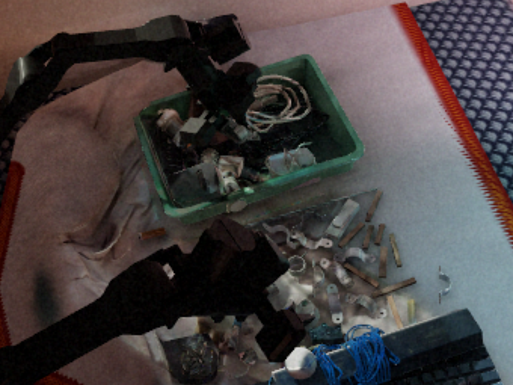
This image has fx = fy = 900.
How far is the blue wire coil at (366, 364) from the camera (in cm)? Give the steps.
Physical size ≈ 7.8 cm
Endpoints: (350, 340), (380, 383)
Size in pixels = √((380 - 350)² + (383 - 340)²) = 52 px
Distance from the camera = focal length × physical size / size in pixels = 900 × 7.8 / 52 = 135.0 cm
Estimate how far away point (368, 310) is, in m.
1.49
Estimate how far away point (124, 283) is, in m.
1.05
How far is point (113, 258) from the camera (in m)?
1.63
